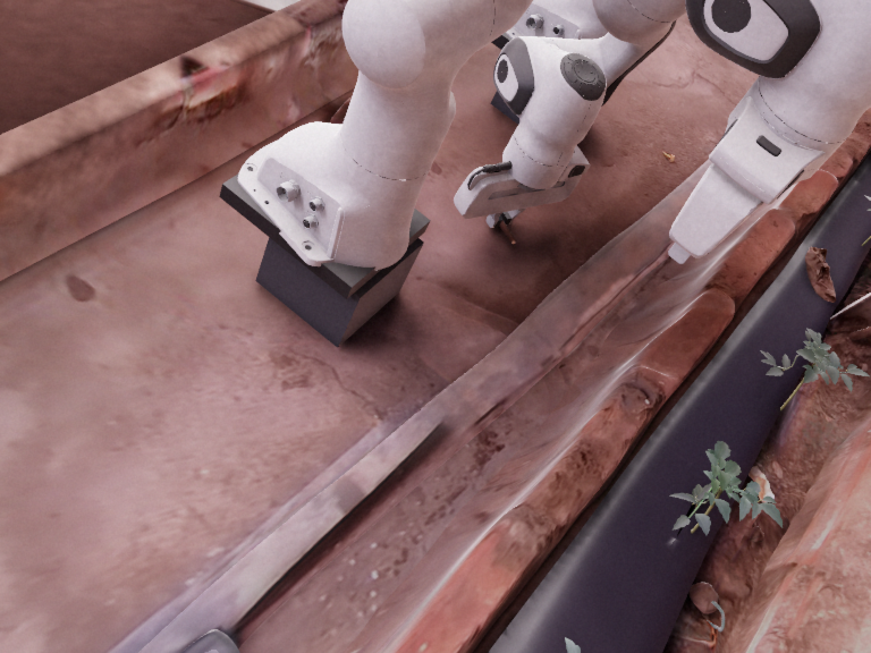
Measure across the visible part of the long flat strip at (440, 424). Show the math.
True size ≈ 6.9 cm
Edges: (424, 406), (461, 447)
Size in the image = sqrt((461 - 424)^2 + (447 - 406)^2) = 55 px
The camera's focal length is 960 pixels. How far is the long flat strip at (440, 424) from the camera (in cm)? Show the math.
Distance from the camera = focal length * true size / size in the image = 960 * 6.9 / 55 = 120.4 cm
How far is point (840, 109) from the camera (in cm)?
74.4
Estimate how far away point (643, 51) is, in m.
1.252
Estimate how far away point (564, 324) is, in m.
1.357
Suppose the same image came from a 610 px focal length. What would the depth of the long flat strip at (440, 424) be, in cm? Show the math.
Distance from the camera = focal length * true size / size in the image = 610 * 6.9 / 55 = 76.5 cm
